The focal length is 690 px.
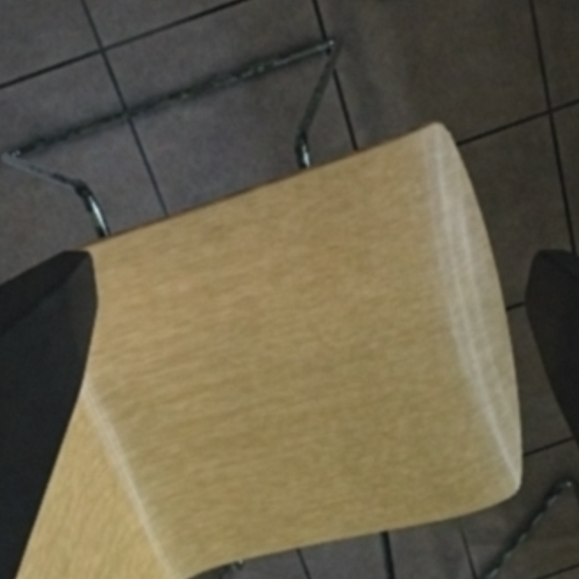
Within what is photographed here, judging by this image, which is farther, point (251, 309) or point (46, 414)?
point (251, 309)

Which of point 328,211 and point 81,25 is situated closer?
point 328,211

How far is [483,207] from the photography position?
111.1 cm

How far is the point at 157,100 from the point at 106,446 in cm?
50.8

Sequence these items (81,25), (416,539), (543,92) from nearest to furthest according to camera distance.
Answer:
(81,25)
(543,92)
(416,539)

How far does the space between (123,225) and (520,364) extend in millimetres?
713

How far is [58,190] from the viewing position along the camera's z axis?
3.218 ft

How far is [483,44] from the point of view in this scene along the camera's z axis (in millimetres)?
1014

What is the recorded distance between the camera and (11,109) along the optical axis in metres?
0.928

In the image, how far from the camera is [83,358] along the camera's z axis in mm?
101

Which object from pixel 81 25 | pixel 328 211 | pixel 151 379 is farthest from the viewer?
pixel 81 25

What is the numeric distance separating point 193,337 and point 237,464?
0.474ft

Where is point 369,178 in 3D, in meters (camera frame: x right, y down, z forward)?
(0.065, -0.092, 0.575)

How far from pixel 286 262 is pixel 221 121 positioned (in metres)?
0.453

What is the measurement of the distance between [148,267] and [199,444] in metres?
0.189

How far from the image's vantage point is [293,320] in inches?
24.58

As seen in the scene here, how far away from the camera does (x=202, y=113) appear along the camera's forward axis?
977 millimetres

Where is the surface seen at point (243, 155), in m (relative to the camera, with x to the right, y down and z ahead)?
(-0.069, -0.198, 1.010)

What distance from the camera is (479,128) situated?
106.1 cm

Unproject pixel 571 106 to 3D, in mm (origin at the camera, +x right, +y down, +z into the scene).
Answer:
(426, -279, 1073)

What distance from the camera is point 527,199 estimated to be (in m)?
1.118

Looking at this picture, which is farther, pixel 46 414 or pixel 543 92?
pixel 543 92

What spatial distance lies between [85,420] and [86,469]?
0.043m
